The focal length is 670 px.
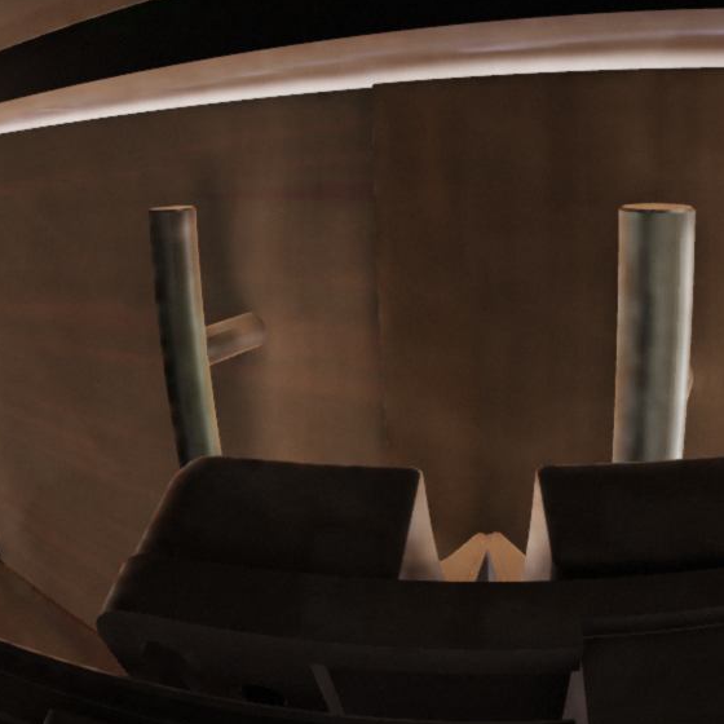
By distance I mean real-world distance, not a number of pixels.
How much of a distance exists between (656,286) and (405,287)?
0.228 ft

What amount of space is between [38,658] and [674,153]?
12.3 cm

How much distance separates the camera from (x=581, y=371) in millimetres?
135

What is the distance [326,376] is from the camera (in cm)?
18.1

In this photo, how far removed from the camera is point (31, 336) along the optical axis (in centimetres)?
26.9

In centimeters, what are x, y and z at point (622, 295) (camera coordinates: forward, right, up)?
(9.6, 4.0, 0.9)

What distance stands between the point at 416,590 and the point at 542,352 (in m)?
0.106

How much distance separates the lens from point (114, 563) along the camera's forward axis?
0.930ft

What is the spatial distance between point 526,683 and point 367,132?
0.446 ft

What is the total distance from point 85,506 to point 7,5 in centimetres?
23.0

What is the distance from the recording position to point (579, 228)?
0.126 m

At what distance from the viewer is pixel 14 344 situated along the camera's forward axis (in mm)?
281

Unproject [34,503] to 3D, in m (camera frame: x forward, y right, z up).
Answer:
(0.316, -0.169, -0.078)

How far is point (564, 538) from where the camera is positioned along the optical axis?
4.2cm

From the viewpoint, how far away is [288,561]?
4.4 centimetres

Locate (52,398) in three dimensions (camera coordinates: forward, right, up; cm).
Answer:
(27.2, -13.4, -2.1)

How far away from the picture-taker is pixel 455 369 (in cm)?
15.1
